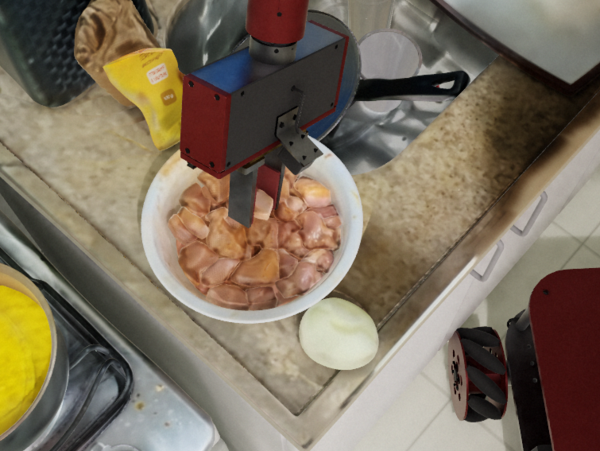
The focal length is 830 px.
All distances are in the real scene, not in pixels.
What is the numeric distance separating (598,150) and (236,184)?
0.96 metres

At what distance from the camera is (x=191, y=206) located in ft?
2.63

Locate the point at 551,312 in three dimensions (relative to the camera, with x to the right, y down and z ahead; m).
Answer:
(0.415, 0.143, 1.376)

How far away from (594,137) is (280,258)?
697 millimetres

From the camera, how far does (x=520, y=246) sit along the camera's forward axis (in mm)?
1497

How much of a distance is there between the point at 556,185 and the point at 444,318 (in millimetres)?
272

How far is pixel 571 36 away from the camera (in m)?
0.94

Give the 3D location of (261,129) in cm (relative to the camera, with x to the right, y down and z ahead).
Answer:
(-3.1, -7.6, 66.0)

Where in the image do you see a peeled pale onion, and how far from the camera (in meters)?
[354,347], 0.756 meters

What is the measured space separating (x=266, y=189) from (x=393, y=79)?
32.3 cm

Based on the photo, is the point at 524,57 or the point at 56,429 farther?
the point at 524,57

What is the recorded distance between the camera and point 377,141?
3.632 feet

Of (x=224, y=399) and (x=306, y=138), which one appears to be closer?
(x=306, y=138)

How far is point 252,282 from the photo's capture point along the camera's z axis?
0.78 metres

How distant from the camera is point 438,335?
136.9 centimetres

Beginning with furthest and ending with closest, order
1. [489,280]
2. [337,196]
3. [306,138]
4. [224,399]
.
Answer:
1. [489,280]
2. [224,399]
3. [337,196]
4. [306,138]

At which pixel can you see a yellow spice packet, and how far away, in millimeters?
[156,79], 835 millimeters

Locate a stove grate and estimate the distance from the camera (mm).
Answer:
[47, 288], 825 mm

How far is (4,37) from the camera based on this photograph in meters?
0.82

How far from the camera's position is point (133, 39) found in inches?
33.50
